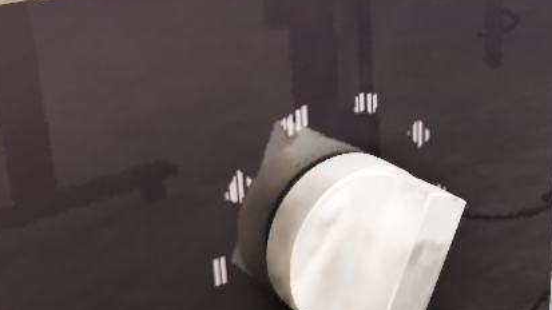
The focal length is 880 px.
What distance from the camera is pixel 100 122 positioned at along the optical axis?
6.14 inches

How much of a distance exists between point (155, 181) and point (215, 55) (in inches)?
1.03

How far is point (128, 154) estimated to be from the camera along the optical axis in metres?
0.16

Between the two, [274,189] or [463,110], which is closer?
[274,189]

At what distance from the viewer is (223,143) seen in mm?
171

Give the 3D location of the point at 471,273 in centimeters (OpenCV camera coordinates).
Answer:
(4.8, 2.9, 22.1)

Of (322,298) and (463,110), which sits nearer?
(322,298)

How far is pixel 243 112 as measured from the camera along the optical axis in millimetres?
172

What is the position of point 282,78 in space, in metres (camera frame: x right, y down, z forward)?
(0.001, -0.015, 0.174)

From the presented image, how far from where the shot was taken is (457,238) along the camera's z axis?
0.705ft

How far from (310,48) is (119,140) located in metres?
0.04

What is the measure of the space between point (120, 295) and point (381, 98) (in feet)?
0.23

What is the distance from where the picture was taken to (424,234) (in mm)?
168

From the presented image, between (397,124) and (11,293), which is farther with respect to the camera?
(397,124)

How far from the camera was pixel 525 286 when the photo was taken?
234mm

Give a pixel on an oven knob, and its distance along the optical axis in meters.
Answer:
(392, 225), 0.172 meters

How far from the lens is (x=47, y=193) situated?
6.07 inches
